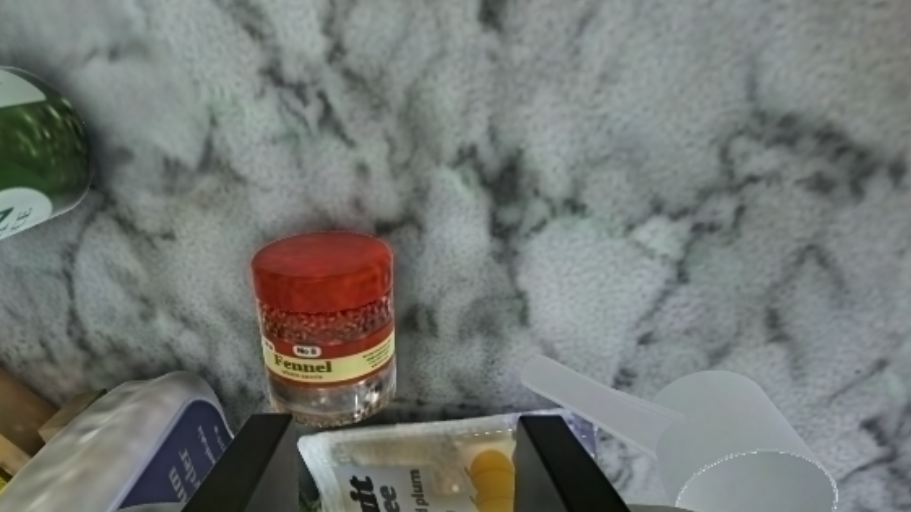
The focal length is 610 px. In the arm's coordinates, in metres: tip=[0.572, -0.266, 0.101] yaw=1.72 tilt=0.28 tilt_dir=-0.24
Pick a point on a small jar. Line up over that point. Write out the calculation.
Small jar: at (328, 363)
Going straight down, the gripper lands at: (446, 243)
Offset right in the picture ≈ -0.032 m
Offset up in the picture ≈ -0.024 m
Picture right, in the arm's axes = (cos(yaw), sin(yaw)) = (cos(1.72), sin(1.72)) = (-0.149, 0.989)
Picture up, in the arm's axes = (-sin(yaw), cos(yaw)) = (-0.989, -0.149)
Move = offset right · picture right + offset up · picture up = -0.032 · (-0.149, 0.989) + (-0.024) · (-0.989, -0.149) = (0.029, -0.028) m
Goal = tip + move = (0.572, -0.266) + (0.029, -0.028) = (0.601, -0.294) m
Distance to move = √(0.029² + (-0.028)²) = 0.040 m
Lined up to begin with (within 0.02 m)? 0.040 ≥ 0.02, so no
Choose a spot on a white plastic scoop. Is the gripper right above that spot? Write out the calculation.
White plastic scoop: at (702, 421)
Going straight down, the gripper lands at: (446, 243)
Offset right in the picture ≈ 0.083 m
Offset up in the picture ≈ -0.045 m
Picture right, in the arm's axes = (cos(yaw), sin(yaw)) = (cos(1.72), sin(1.72)) = (-0.149, 0.989)
Picture up, in the arm's axes = (-sin(yaw), cos(yaw)) = (-0.989, -0.149)
Move = offset right · picture right + offset up · picture up = 0.083 · (-0.149, 0.989) + (-0.045) · (-0.989, -0.149) = (0.032, 0.089) m
Goal = tip + move = (0.572, -0.266) + (0.032, 0.089) = (0.604, -0.177) m
Distance to move = √(0.032² + 0.089²) = 0.095 m
Lined up (within 0.02 m)? 0.095 ≥ 0.02, so no
